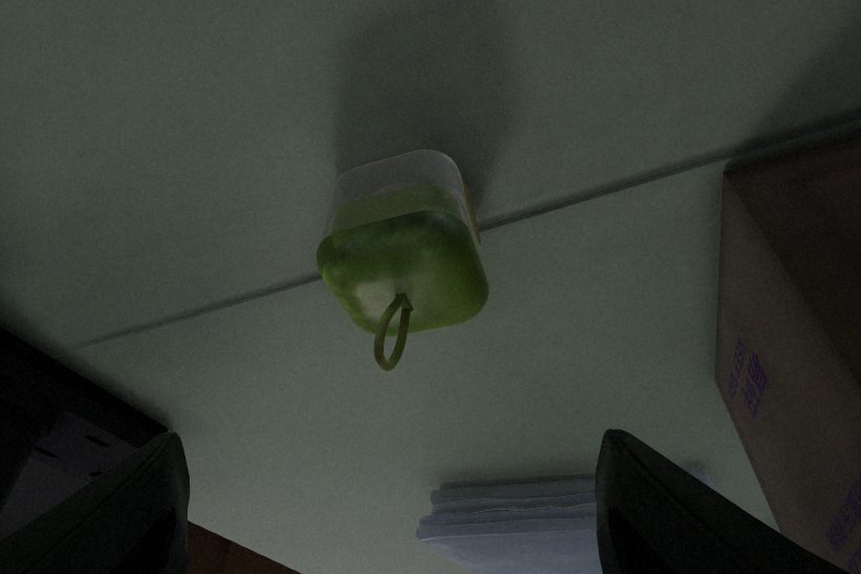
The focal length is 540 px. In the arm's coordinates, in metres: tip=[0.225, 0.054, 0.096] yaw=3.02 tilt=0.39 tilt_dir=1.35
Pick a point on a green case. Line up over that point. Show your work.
Green case: pixel (427, 252)
Spot straight below the gripper: (398, 126)
Offset right in the image ≈ 0.008 m
Offset up in the image ≈ -0.009 m
Image right, in the arm's axes = (cos(yaw), sin(yaw)) = (cos(3.02), sin(3.02)) = (-0.993, 0.121)
Image up, in the arm's axes = (-sin(yaw), cos(yaw)) = (-0.121, -0.993)
Move = offset right · image right + offset up · image up = 0.008 · (-0.993, 0.121) + (-0.009) · (-0.121, -0.993) = (-0.007, 0.010) m
Target = tip + move = (0.225, 0.054) + (-0.007, 0.010) = (0.218, 0.064) m
Distance to move = √((-0.007)² + 0.010²) = 0.012 m
Already lined up (within 0.02 m)? 0.012 < 0.02, so yes
